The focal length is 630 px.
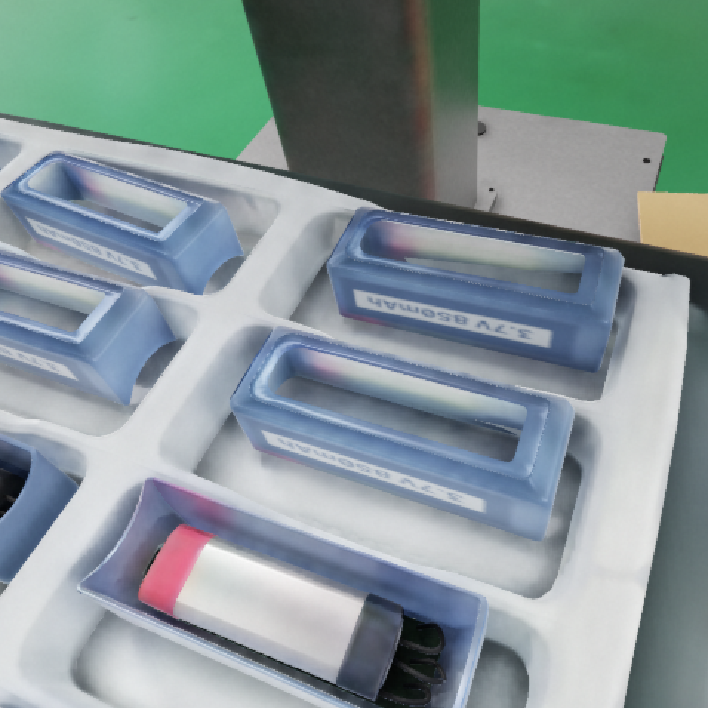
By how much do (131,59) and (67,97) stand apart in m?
0.222

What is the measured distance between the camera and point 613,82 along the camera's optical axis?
1500 millimetres

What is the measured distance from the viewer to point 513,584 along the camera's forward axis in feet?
0.468

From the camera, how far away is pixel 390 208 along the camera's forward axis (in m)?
0.227

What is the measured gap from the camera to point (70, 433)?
16.3 centimetres

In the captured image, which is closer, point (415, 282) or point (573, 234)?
point (415, 282)

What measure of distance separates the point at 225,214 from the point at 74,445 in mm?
83

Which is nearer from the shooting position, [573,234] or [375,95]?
[573,234]

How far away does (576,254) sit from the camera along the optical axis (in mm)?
166

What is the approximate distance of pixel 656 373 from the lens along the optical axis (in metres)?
0.148

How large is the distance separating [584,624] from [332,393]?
0.089 m

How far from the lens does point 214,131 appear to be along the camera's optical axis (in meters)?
1.603

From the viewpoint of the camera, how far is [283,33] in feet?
1.563

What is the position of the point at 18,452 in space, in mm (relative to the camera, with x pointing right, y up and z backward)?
(-81, -23, -159)

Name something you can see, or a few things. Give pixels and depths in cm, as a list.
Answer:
- empty housing (282,428): 15.3 cm

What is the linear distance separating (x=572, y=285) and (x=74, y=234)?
0.524 feet

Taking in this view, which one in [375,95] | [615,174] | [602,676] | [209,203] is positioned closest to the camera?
[602,676]

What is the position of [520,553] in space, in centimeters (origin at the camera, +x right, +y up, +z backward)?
(3.9, -4.6, -14.6)
